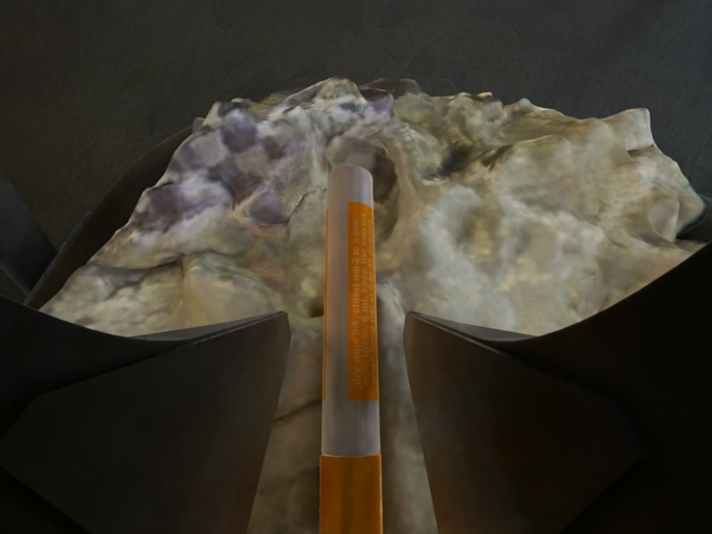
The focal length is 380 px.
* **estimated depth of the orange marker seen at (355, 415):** 10.4 centimeters
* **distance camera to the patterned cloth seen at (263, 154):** 18.1 centimeters
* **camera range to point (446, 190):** 16.5 centimeters
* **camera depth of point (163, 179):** 17.1 centimeters
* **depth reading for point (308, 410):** 12.5 centimeters
